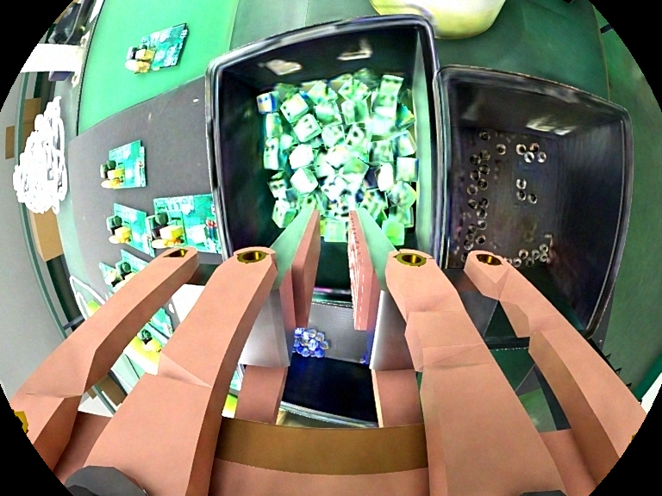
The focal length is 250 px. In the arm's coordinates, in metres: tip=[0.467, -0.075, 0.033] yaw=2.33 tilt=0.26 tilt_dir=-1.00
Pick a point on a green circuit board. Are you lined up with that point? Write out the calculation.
Green circuit board: pixel (167, 46)
Going straight down, the gripper lands at: (346, 219)
Error right in the image ≈ -0.173 m
Error up in the image ≈ 0.159 m
Image right, in the arm's axes = (cos(yaw), sin(yaw)) = (cos(2.33), sin(2.33)) = (-0.688, 0.725)
Image up, in the arm's axes = (-sin(yaw), cos(yaw)) = (-0.725, -0.688)
Move = error right * image right + error up * image up = -0.173 * (-0.688, 0.725) + 0.159 * (-0.725, -0.688) = (0.004, -0.235) m
New position = tip + move = (0.467, -0.075) + (0.004, -0.235) = (0.471, -0.310) m
Distance to move = sqrt(0.004^2 + (-0.235)^2) = 0.235 m
Lined up (within 0.02 m)? 0.235 >= 0.02, so no
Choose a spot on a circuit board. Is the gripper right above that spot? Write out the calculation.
Circuit board: pixel (124, 223)
Going straight down, the gripper lands at: (346, 219)
Error right in the image ≈ -0.257 m
Error up in the image ≈ -0.017 m
Image right, in the arm's axes = (cos(yaw), sin(yaw)) = (cos(2.33), sin(2.33)) = (-0.688, 0.725)
Image up, in the arm's axes = (-sin(yaw), cos(yaw)) = (-0.725, -0.688)
Move = error right * image right + error up * image up = -0.257 * (-0.688, 0.725) + (-0.017) * (-0.725, -0.688) = (0.189, -0.175) m
New position = tip + move = (0.467, -0.075) + (0.189, -0.175) = (0.656, -0.250) m
Distance to move = sqrt(0.189^2 + (-0.175)^2) = 0.258 m
Lined up (within 0.02 m)? 0.258 >= 0.02, so no
